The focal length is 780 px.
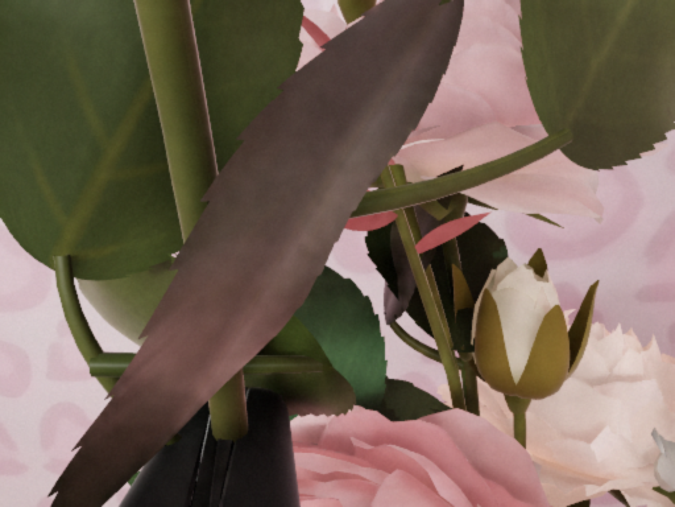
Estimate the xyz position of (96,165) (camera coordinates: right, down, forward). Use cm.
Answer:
(-2.4, -0.9, 8.0)

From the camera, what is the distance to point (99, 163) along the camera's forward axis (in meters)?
0.080

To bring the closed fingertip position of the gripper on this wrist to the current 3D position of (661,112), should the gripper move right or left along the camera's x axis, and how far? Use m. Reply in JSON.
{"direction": "right", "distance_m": 0.049}

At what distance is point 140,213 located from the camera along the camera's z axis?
82mm

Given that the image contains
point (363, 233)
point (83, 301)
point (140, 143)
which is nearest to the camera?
point (140, 143)

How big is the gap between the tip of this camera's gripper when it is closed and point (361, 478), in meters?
0.045

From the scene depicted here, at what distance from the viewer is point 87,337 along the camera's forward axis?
3.02 inches

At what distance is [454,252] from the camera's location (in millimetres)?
159

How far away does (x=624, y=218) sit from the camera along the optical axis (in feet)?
1.383

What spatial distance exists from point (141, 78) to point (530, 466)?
0.253 ft

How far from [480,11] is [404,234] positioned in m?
0.039

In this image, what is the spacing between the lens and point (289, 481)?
77 millimetres

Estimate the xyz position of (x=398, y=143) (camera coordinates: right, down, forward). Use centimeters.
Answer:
(0.5, -0.8, 6.0)

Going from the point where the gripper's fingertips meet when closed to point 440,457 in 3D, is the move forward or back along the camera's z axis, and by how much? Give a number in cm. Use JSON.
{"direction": "forward", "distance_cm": 3.0}

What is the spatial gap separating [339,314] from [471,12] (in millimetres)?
64

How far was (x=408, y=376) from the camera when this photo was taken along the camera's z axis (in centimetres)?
48.4

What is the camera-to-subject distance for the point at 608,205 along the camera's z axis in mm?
419

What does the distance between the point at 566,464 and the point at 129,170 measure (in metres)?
0.126

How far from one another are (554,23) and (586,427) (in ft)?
0.343

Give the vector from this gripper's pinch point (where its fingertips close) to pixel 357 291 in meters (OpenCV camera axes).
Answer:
(0.016, -0.015, 0.061)

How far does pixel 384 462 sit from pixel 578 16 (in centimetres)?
8.3

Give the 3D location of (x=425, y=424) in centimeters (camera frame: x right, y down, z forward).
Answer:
(1.4, 2.7, 12.3)

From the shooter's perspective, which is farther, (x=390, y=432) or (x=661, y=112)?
(x=390, y=432)

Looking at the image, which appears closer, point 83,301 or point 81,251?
point 81,251

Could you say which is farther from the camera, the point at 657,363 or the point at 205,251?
the point at 657,363

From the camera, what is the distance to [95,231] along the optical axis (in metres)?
0.079

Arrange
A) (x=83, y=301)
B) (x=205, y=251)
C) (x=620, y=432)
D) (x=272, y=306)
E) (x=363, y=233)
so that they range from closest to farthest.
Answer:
(x=205, y=251), (x=272, y=306), (x=620, y=432), (x=363, y=233), (x=83, y=301)
